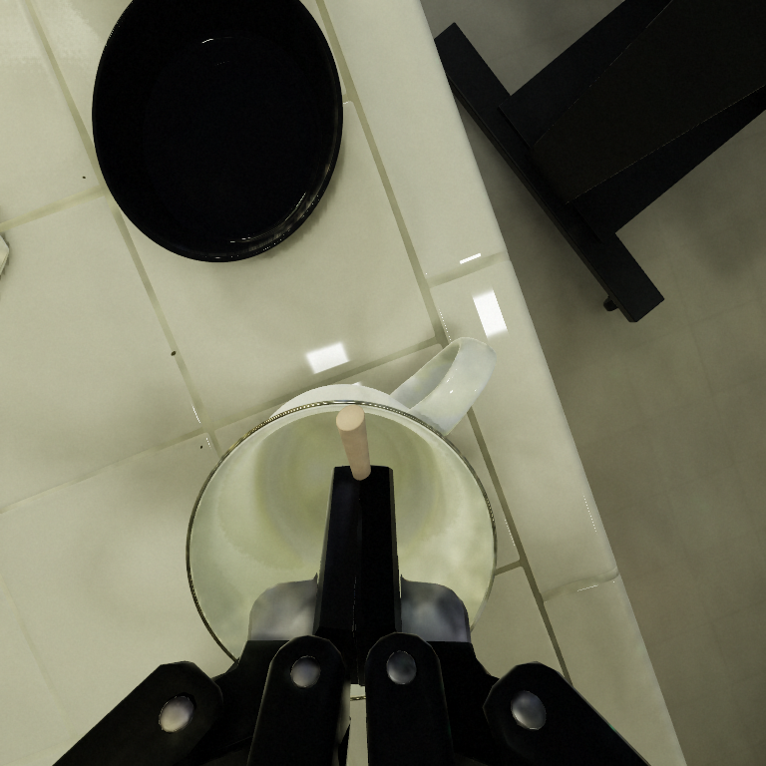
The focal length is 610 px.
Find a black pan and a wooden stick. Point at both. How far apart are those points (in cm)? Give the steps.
Black pan: pixel (169, 105), depth: about 23.9 cm
Wooden stick: pixel (357, 434), depth: about 8.6 cm
Gap across the image: about 14.2 cm
Depth gap = 23.9 - 8.6 = 15.3 cm
Distance = sqrt(gap across the image^2 + depth gap^2) = sqrt(14.2^2 + 15.3^2) = 20.9 cm
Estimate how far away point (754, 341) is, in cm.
122.8
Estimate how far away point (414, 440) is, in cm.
26.5
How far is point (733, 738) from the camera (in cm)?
131.4
